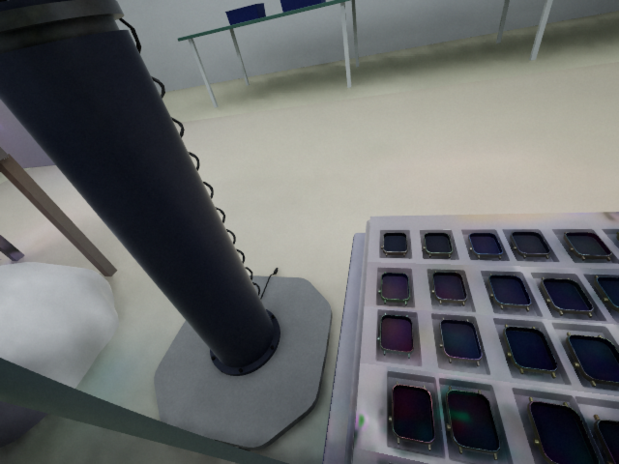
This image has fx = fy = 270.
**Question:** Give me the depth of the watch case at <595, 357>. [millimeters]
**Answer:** approx. 270 mm

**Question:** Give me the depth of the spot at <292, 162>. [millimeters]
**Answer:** approx. 1783 mm

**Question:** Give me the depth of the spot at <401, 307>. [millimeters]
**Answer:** approx. 347 mm

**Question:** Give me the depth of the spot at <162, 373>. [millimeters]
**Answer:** approx. 787 mm

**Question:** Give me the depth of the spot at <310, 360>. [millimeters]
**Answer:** approx. 736 mm

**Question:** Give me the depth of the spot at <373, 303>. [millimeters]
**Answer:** approx. 360 mm

